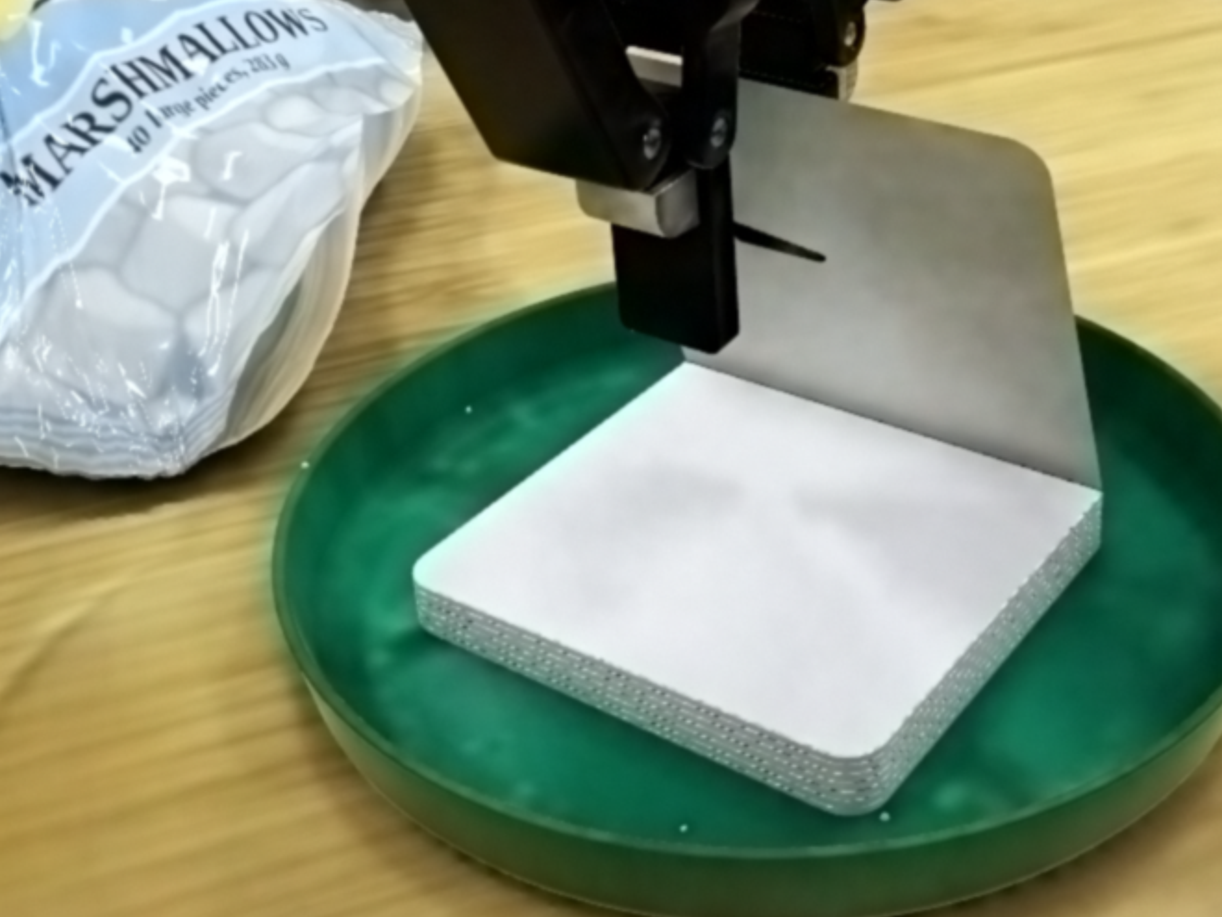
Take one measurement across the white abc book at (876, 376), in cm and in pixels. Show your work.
True size ≈ 11.7 cm
Edge pixels: (642, 727), (1029, 148)
Apparent size = sqrt((1029 - 642)^2 + (727 - 148)^2) = 696 px
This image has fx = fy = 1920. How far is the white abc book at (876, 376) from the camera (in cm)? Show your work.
Distance from the camera = focal length * true size / apparent size = 1920 * 11.7 / 696 = 32.3 cm
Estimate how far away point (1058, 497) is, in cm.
36.8
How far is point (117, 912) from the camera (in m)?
0.29
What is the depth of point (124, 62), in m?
0.43
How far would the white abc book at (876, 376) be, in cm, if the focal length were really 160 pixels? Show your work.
Distance from the camera = focal length * true size / apparent size = 160 * 11.7 / 696 = 2.7 cm
